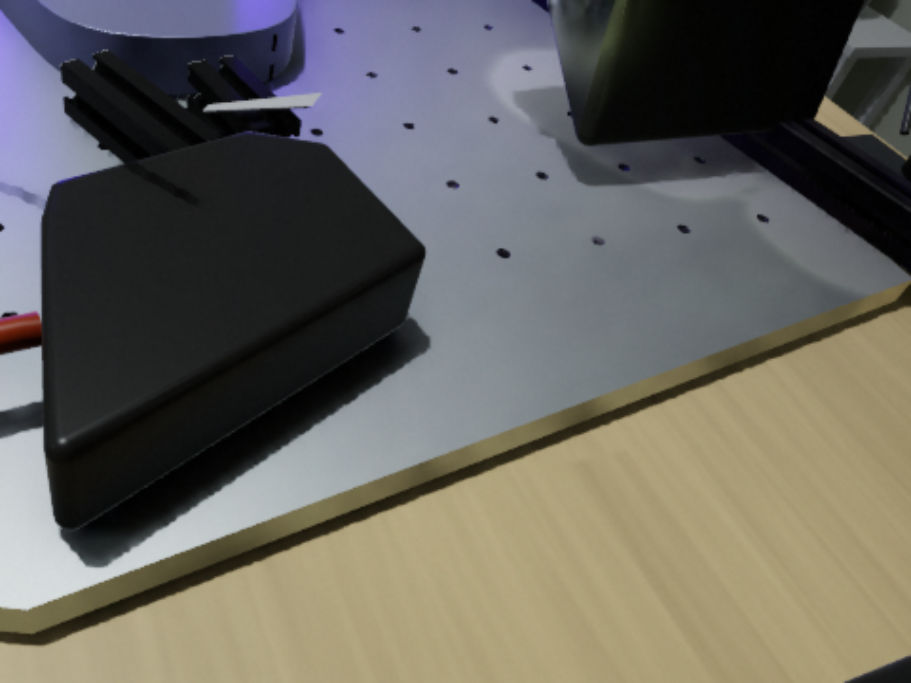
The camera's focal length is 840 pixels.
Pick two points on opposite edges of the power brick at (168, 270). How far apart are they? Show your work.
Actual size ≈ 8.1 cm
Edges: (104, 168), (259, 415)
Size in pixels = √((259 − 104)² + (415 − 168)²) = 292 px
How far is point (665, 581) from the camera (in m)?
0.219
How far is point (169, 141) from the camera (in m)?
0.266
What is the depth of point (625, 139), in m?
0.320
